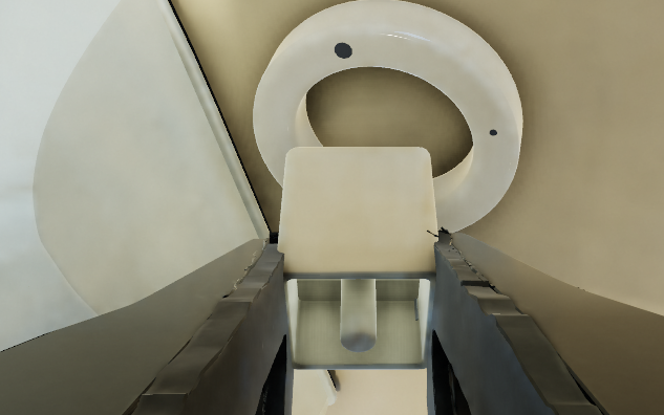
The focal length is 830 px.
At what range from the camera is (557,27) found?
0.109 meters

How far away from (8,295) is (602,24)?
81mm

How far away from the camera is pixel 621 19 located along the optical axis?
0.106m

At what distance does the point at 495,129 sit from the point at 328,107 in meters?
0.028

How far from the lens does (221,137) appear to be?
13.1 cm

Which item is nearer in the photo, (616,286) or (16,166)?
(16,166)

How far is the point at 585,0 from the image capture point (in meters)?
0.105

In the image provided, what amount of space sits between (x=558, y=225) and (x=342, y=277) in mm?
55

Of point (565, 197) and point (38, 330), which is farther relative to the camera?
point (565, 197)

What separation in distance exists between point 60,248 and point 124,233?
1.2cm

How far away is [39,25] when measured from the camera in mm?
100

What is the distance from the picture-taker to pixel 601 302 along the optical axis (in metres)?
0.063

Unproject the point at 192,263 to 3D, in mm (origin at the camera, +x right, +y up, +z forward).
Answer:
(-21, -9, 127)

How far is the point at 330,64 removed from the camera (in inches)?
4.36

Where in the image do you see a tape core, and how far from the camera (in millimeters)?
[316, 48], 110 millimeters

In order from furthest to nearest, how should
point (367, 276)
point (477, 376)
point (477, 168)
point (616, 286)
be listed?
point (616, 286) → point (477, 168) → point (367, 276) → point (477, 376)

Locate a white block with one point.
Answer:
(332, 237)

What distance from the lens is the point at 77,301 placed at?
10.4 cm

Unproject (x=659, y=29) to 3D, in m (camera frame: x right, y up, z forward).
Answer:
(0.042, 0.023, 0.105)
